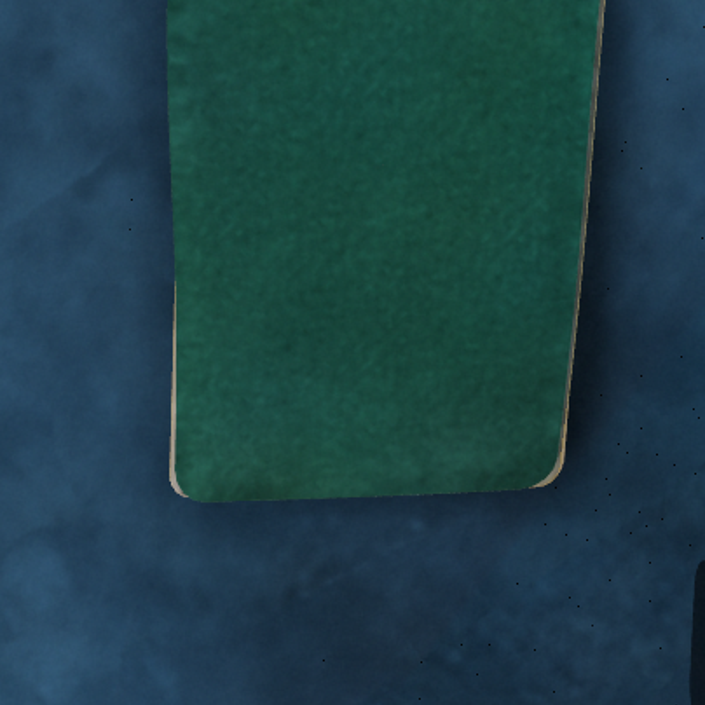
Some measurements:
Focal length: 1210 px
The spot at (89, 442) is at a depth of 23.4 cm.
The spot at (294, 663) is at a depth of 24.5 cm.
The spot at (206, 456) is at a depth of 20.4 cm.
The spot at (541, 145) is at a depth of 19.3 cm.
